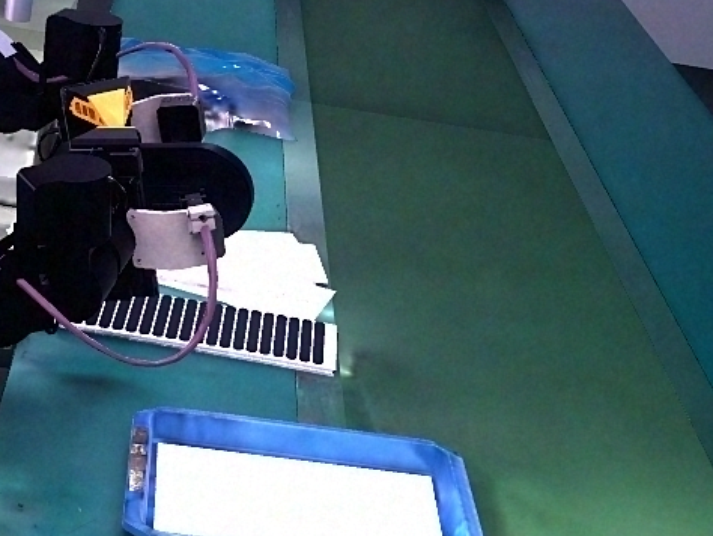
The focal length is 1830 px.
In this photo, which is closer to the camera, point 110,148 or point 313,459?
point 110,148

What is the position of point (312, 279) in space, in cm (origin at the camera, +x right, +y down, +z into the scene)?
(-5.4, 1.4, 222.2)

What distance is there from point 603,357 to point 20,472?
79.3cm

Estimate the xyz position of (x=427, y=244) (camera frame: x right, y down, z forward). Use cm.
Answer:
(9.5, -3.1, 243.3)

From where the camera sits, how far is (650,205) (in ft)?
9.064

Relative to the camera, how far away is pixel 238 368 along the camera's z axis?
1.968 metres

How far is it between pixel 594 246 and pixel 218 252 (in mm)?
1086

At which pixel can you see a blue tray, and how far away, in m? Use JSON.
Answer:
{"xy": [306, 441], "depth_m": 1.795}

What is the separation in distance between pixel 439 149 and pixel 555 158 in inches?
7.81

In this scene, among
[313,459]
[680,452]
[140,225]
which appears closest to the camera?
[140,225]

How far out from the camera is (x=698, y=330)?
2.319 meters

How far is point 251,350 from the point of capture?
199.8cm

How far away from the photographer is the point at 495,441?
75.53 inches

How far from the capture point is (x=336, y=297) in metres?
2.206

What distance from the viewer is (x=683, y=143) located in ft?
10.218

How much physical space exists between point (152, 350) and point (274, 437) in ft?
0.790

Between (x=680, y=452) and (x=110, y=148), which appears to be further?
(x=680, y=452)

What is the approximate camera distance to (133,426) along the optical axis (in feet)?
5.676

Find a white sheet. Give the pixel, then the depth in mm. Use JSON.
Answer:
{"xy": [273, 265], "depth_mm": 2239}
